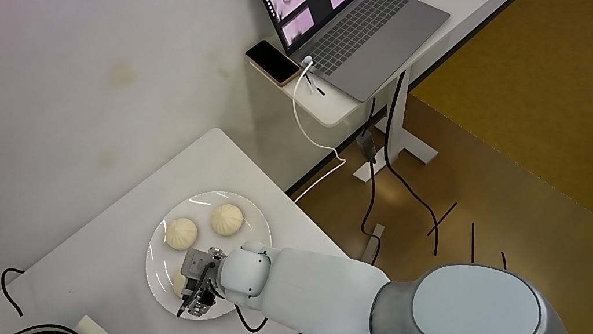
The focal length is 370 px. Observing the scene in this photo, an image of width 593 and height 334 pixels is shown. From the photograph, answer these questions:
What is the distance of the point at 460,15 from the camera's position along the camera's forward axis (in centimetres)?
98.1

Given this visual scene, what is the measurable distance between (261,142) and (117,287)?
663 mm

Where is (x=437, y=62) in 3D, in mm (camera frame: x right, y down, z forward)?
(760, -560, 1991)

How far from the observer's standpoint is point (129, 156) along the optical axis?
3.192 feet

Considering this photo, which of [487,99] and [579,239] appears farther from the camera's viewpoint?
[487,99]

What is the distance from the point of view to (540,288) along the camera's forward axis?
144.6cm

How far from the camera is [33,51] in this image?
0.669 m

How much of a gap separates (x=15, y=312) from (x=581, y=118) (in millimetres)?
2314

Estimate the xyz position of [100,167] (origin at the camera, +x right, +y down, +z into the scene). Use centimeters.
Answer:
(-49.4, 0.1, 93.2)

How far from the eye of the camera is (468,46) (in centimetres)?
208.1

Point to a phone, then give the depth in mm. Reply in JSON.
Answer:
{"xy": [271, 66], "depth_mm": 967}

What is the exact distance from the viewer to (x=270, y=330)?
818mm

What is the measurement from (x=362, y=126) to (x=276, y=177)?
0.555 meters

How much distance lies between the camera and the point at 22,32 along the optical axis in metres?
0.640

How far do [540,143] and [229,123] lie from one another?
1475mm

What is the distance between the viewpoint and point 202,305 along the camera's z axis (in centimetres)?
73.4

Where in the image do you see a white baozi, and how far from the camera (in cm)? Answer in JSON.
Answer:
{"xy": [224, 218], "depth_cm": 90.0}

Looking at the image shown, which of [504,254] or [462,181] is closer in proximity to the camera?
[504,254]

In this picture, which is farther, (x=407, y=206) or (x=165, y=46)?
(x=407, y=206)
